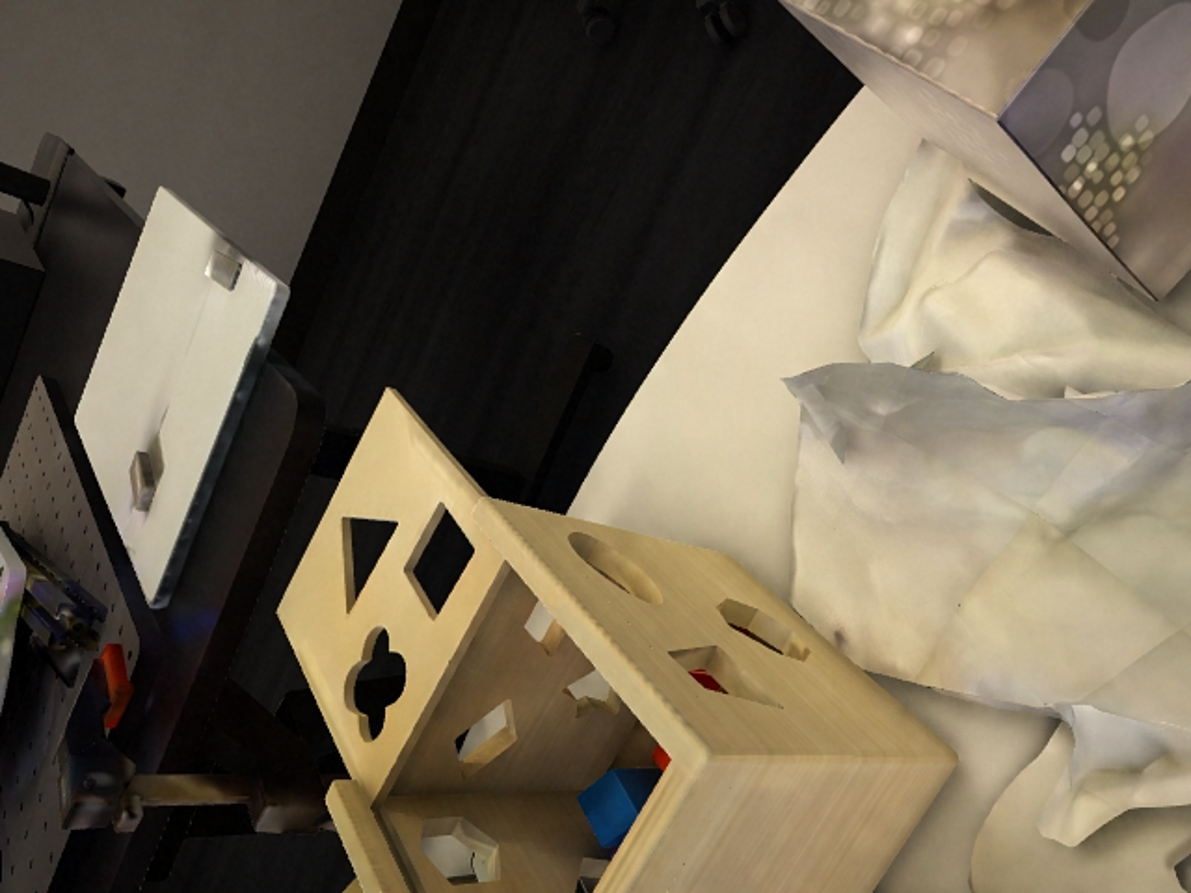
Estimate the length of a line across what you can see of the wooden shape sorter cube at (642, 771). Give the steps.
True span ≈ 28.5 cm
Opposite edges: (284, 593), (875, 887)
Apparent span = √((875 − 284)² + (887 − 593)²) = 660 px
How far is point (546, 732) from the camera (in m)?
0.404
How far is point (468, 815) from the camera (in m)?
0.380
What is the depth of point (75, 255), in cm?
87.3
